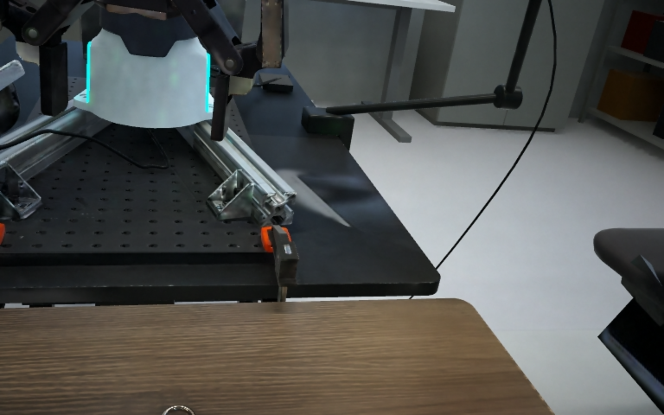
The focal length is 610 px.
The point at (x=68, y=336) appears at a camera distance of 477 mm.
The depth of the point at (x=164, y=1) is 302 mm.
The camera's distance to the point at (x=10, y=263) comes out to 542 mm.
